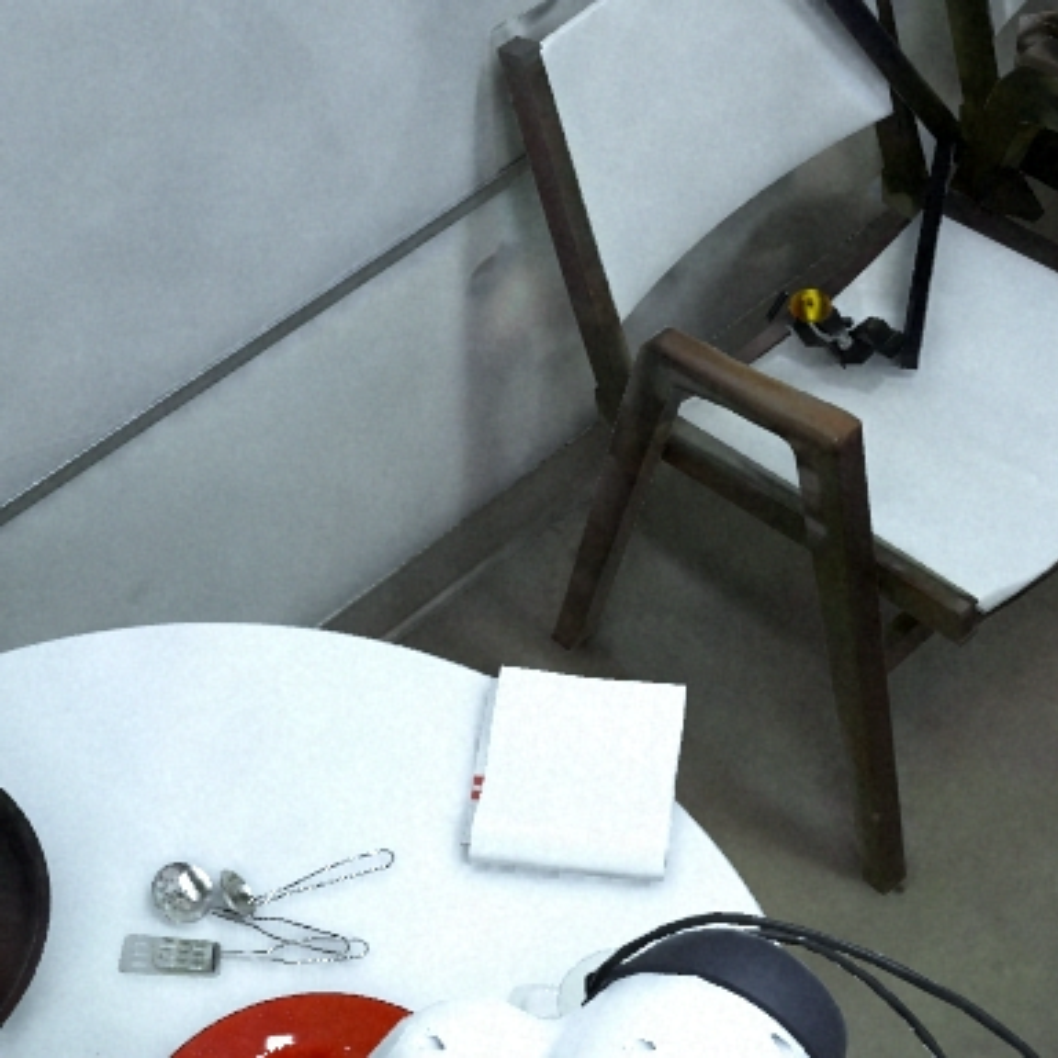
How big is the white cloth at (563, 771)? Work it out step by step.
Physical span ~ 14.8 cm
Edge pixels: (476, 762), (674, 784)
Span in the image = sqrt((674 - 476)**2 + (784 - 762)**2) = 199 px
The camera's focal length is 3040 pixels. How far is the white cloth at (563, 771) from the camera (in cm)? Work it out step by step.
Distance from the camera = focal length * physical span / span in the image = 3040 * 14.8 / 199 = 226.1 cm
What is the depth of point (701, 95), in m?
2.900
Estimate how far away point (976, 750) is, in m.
3.171
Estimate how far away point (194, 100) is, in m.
2.497
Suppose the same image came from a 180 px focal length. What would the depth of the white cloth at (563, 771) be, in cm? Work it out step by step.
Distance from the camera = focal length * physical span / span in the image = 180 * 14.8 / 199 = 13.4 cm
